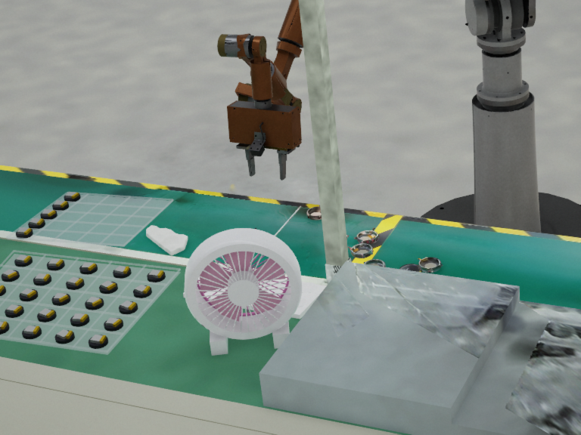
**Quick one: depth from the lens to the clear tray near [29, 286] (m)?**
3.02 meters

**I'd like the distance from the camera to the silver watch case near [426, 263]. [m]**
2.92 meters

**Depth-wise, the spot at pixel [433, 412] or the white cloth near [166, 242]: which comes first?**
the spot at pixel [433, 412]

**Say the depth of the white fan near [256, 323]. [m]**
2.73 meters

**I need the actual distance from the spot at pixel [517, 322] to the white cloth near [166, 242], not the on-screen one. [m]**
0.87 meters

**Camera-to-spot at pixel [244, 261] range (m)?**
2.63 meters

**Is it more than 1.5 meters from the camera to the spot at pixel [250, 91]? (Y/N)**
Y

